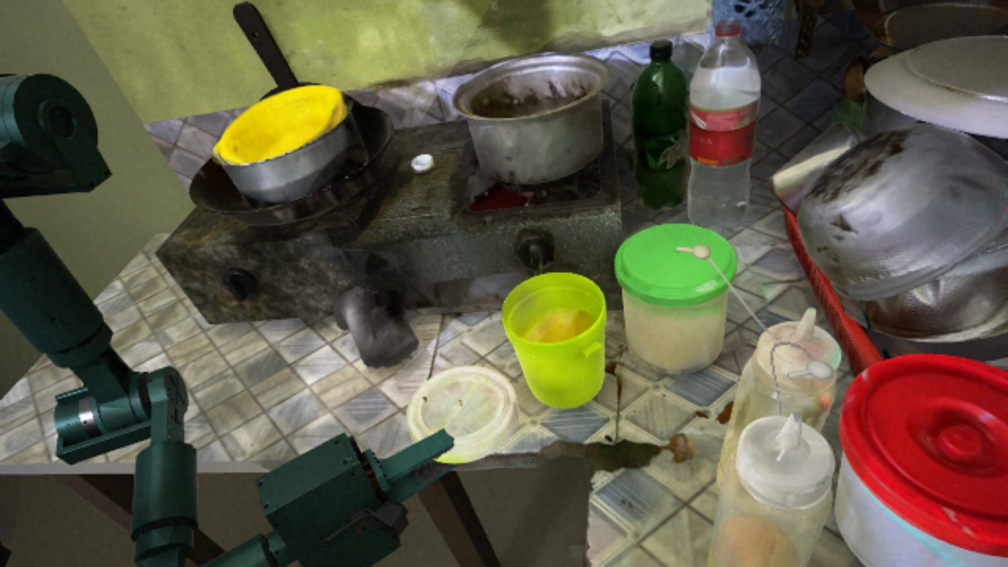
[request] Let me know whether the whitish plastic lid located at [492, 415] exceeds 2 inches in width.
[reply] yep
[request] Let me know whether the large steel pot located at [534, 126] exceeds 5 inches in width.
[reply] yep
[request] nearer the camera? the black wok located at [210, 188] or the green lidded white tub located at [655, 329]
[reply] the green lidded white tub
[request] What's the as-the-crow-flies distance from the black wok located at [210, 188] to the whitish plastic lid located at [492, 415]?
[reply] roughly 22.4 inches
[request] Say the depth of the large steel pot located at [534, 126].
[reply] roughly 27.2 inches
